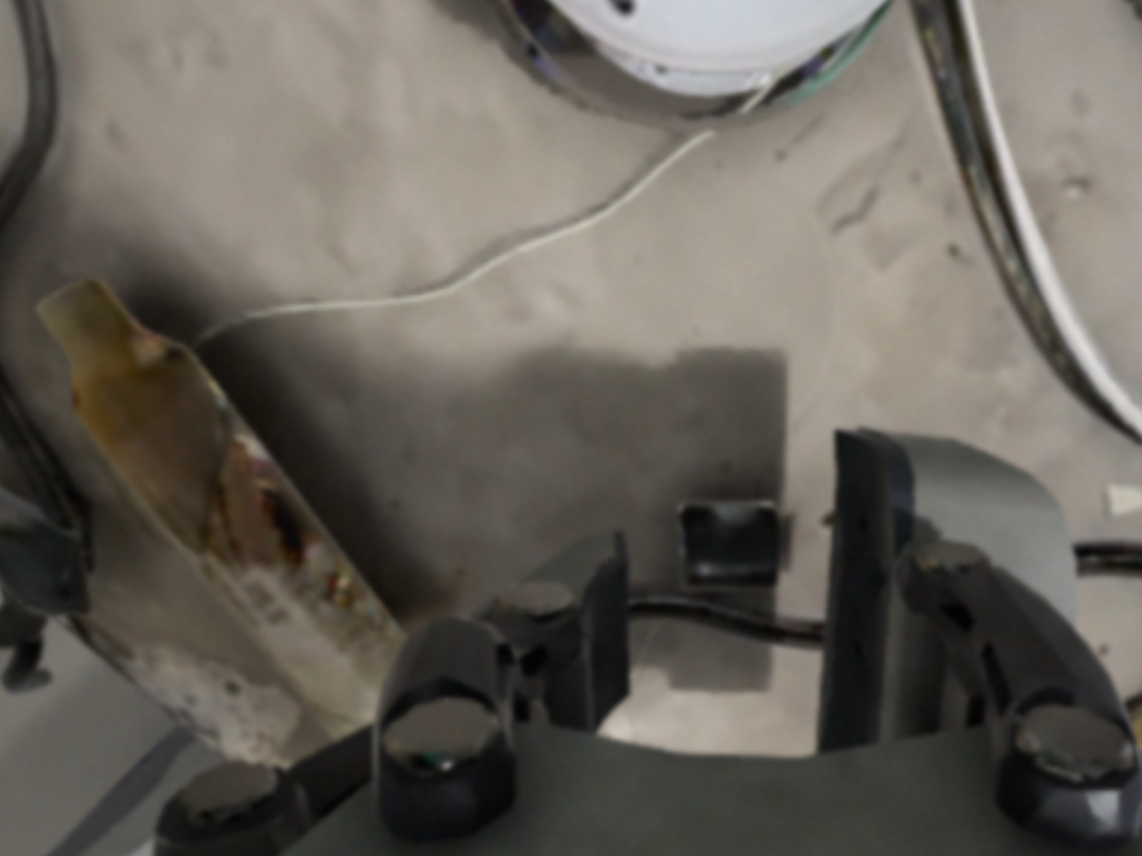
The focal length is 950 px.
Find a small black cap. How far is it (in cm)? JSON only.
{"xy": [737, 556], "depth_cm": 14.9}
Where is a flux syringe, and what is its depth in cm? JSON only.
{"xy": [251, 574], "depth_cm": 14.3}
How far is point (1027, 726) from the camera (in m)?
0.066
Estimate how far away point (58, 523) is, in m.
0.153
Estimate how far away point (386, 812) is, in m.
0.062
